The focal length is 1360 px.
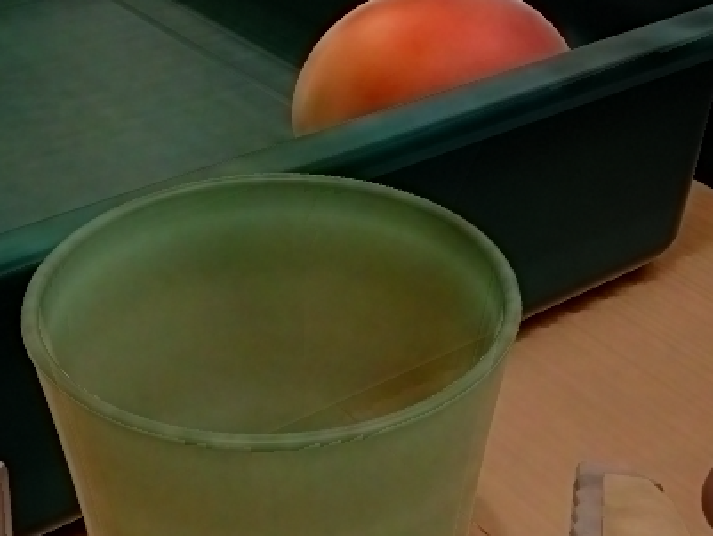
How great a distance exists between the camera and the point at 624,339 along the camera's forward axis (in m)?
0.332

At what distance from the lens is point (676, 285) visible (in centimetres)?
35.3

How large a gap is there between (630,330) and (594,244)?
25 millimetres

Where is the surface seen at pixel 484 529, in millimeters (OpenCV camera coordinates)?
(26, 53, 274)

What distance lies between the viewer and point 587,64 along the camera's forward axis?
0.922 ft

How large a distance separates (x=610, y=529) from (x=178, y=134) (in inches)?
10.64

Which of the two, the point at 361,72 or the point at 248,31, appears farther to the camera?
the point at 248,31

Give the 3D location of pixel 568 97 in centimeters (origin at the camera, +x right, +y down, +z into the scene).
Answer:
(4.3, -3.4, 27.5)

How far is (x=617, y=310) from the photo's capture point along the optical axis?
1.124 ft

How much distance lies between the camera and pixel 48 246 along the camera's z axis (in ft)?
0.716

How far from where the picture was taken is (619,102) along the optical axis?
0.305m

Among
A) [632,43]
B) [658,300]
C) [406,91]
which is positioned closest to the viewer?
[632,43]

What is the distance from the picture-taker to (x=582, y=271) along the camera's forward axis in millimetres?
329

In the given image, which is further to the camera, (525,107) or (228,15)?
(228,15)

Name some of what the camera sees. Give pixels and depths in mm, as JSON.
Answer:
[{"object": "green cup", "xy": [233, 333], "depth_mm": 230}]

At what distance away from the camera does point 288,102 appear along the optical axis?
0.438m

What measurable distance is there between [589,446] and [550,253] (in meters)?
0.047

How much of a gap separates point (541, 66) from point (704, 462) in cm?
9.1
